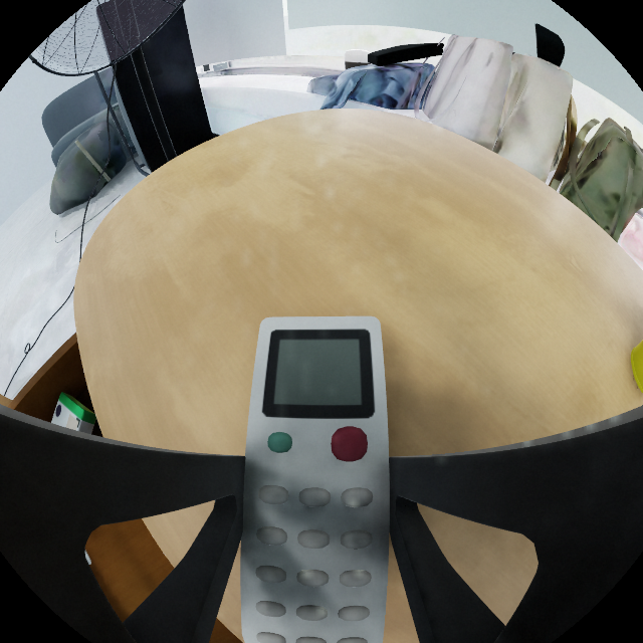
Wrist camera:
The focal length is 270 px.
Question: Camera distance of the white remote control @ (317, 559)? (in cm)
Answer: around 5.1 cm

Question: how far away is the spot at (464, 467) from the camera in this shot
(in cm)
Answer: around 3.0 cm

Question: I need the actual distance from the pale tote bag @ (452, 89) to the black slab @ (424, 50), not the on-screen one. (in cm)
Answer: around 21.7 cm

